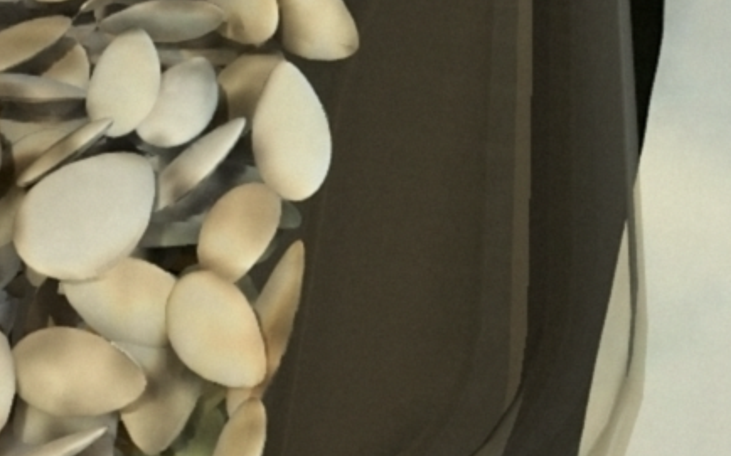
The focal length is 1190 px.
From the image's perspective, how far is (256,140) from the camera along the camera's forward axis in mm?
135

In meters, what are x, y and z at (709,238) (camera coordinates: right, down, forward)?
(0.049, 0.001, 0.170)

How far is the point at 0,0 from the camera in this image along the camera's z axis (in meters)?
0.157

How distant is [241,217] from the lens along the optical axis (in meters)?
0.128

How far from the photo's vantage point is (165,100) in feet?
0.447

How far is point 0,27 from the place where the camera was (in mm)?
155

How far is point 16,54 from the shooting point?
13.8 centimetres

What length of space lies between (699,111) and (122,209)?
95 millimetres

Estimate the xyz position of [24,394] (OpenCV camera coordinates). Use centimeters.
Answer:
(-3.5, 1.7, 12.2)

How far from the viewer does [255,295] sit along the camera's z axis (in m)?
0.139

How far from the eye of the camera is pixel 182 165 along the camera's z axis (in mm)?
133

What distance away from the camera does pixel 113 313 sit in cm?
12.7

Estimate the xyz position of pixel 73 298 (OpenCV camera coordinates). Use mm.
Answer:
(-31, 8, 127)
